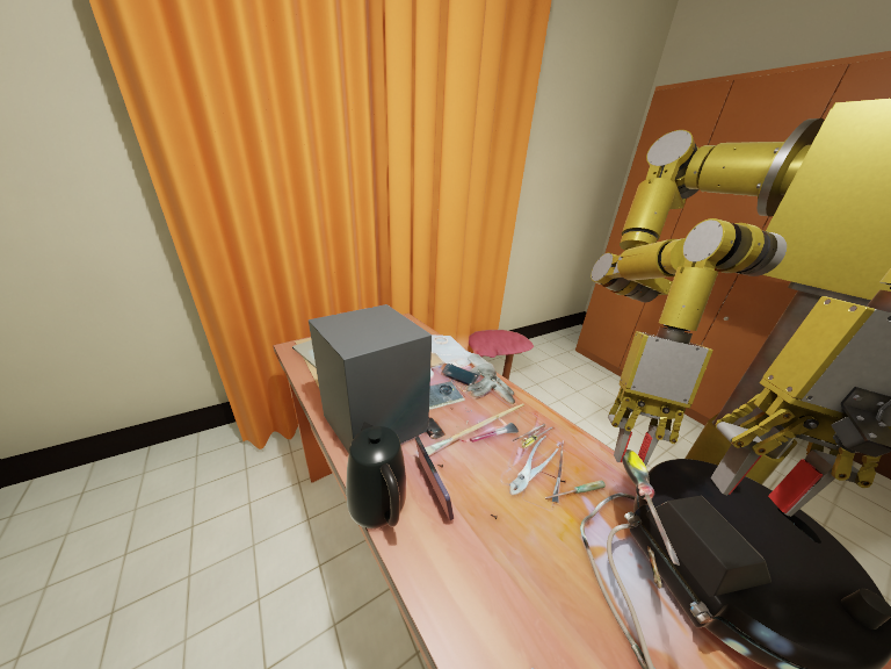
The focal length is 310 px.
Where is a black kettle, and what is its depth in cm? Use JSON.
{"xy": [379, 473], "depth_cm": 52.8}
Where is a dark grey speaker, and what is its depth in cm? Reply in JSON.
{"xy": [372, 374], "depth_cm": 61.2}
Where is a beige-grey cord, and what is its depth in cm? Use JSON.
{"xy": [646, 659], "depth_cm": 41.4}
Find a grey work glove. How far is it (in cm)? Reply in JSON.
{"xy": [485, 371], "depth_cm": 101.2}
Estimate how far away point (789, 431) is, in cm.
28.7
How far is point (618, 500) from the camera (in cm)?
66.2
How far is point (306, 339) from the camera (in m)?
1.151
